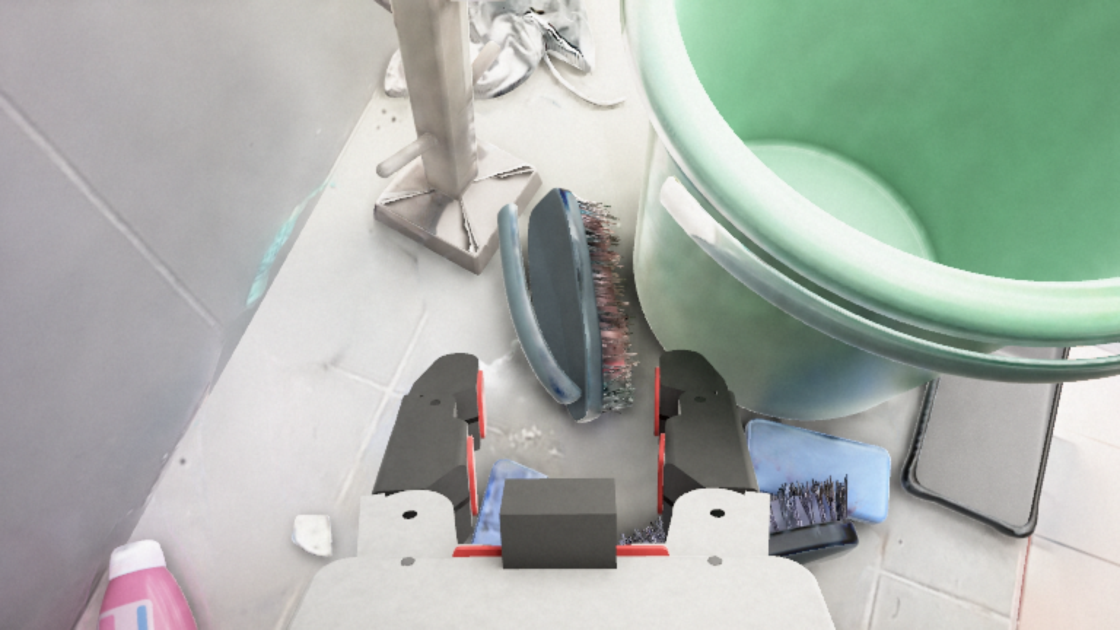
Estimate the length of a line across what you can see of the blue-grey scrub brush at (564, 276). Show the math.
Real span ~ 16.7 cm
Edge pixels: (548, 191), (592, 419)
Apparent span = sqrt((592 - 548)**2 + (419 - 191)**2) = 232 px
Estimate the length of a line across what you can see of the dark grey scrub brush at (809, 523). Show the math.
Real span ~ 4.7 cm
Edge pixels: (804, 487), (816, 564)
Apparent span = sqrt((816 - 804)**2 + (564 - 487)**2) = 78 px
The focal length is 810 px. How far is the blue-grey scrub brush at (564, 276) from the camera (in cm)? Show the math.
Depth = focal length * real span / apparent span = 810 * 16.7 / 232 = 58.3 cm
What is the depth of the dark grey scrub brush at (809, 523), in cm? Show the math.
Depth = focal length * real span / apparent span = 810 * 4.7 / 78 = 48.8 cm
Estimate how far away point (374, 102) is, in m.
0.66
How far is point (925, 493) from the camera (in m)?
0.55
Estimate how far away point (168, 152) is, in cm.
42.6
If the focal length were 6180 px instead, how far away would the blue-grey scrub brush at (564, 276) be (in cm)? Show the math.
Depth = focal length * real span / apparent span = 6180 * 16.7 / 232 = 444.9 cm
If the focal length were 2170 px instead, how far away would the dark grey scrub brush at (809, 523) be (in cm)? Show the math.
Depth = focal length * real span / apparent span = 2170 * 4.7 / 78 = 130.8 cm
